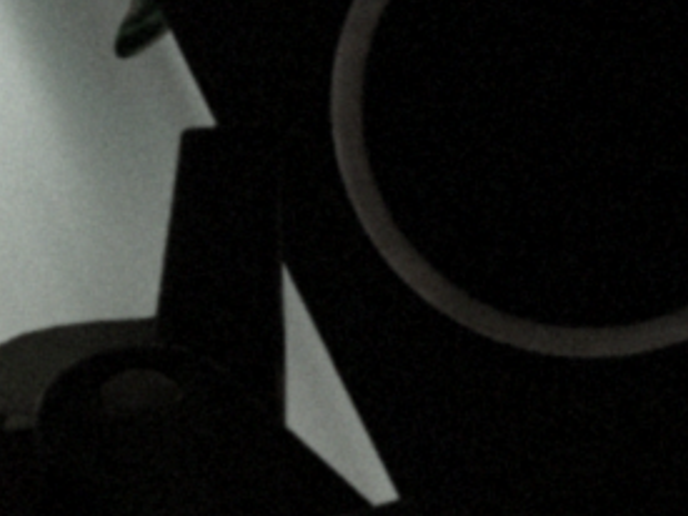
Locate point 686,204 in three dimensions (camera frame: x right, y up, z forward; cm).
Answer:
(2.8, 0.4, 18.3)

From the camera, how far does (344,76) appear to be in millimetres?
184

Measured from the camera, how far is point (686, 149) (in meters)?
0.182

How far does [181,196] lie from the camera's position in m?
0.149

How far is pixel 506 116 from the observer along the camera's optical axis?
0.183 meters

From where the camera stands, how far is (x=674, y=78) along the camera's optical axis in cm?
18.0

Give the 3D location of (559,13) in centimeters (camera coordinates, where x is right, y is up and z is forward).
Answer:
(1.7, 2.0, 18.0)

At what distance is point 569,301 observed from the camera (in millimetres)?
186

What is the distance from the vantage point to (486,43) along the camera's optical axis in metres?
0.182

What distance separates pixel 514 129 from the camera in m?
0.183

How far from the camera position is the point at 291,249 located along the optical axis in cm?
20.7

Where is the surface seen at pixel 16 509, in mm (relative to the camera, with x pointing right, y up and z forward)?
(-18, -14, 121)
